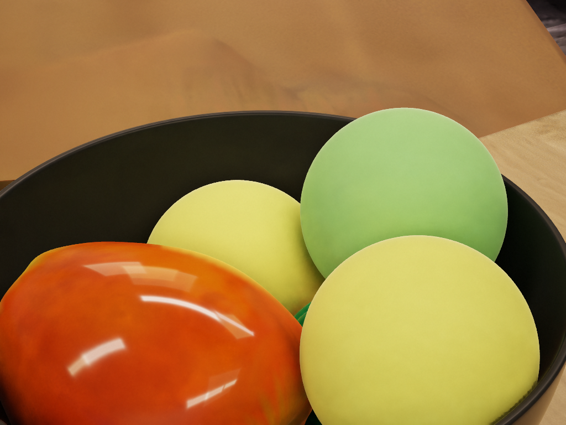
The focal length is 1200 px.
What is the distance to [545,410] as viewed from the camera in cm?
29.3

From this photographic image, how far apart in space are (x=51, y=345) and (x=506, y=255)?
0.462 feet

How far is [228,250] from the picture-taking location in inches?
13.55

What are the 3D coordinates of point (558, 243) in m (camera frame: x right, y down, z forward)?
(0.076, 0.008, 0.329)

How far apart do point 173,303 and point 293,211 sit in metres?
0.08

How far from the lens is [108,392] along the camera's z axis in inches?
11.03

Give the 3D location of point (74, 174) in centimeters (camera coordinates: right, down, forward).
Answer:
(-6.5, -1.2, 37.4)

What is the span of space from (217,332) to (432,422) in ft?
0.18

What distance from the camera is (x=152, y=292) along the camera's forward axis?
291 millimetres

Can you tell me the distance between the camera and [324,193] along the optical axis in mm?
332

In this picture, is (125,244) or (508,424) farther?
(125,244)

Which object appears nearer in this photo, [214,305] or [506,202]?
[214,305]

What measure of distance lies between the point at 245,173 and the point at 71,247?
93 mm

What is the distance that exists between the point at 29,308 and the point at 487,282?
11.4cm

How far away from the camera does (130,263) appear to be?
11.87 inches

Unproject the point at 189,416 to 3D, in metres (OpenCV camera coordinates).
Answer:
(-0.021, 0.047, 0.277)

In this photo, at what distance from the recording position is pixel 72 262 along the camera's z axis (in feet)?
1.01

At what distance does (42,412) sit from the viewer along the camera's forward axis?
0.29 meters

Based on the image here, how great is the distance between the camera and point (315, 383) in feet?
0.93

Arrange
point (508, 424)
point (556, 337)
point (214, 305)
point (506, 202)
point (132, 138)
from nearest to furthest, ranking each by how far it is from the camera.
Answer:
point (508, 424)
point (214, 305)
point (556, 337)
point (506, 202)
point (132, 138)

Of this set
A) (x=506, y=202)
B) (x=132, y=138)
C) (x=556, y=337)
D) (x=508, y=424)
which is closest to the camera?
(x=508, y=424)

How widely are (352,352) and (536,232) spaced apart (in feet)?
0.30
